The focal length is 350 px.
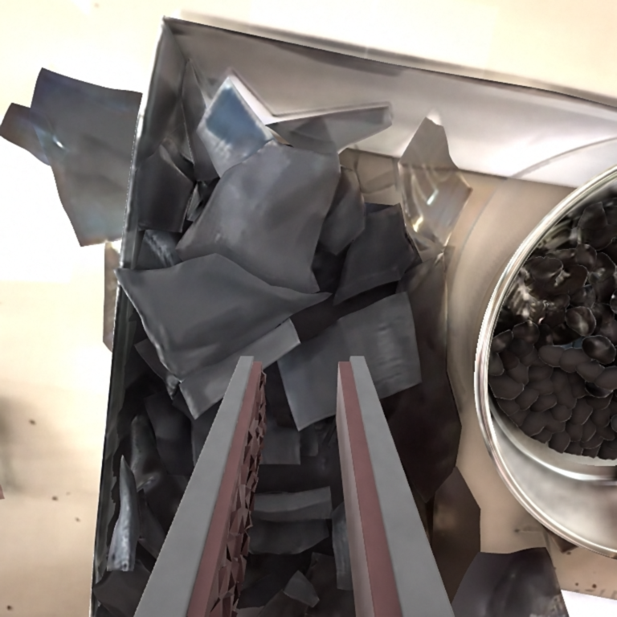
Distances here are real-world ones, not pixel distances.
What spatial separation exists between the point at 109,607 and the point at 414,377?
0.192 metres

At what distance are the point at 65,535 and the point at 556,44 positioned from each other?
1.413 feet

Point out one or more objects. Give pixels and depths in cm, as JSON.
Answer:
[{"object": "translucent grey-brown scrap", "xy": [436, 201], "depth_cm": 20.3}]

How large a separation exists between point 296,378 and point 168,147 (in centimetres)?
13.1

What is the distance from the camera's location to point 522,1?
0.199 metres

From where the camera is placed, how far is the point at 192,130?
0.173m

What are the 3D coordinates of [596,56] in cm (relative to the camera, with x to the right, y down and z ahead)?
(16.5, -14.5, 20.2)

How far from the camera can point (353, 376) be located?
3.19 inches

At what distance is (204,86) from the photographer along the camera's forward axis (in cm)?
18.3

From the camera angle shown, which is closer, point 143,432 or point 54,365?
point 143,432

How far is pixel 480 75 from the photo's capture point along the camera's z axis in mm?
203

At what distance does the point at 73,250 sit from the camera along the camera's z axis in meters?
0.214

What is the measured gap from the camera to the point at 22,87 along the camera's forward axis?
0.670 ft

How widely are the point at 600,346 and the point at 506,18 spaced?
7.54 inches

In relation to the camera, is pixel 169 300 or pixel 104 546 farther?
pixel 104 546

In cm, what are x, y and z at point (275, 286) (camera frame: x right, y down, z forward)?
(-1.4, -1.0, 15.4)

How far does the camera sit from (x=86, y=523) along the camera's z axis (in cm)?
23.4

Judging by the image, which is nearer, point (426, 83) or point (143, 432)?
point (426, 83)
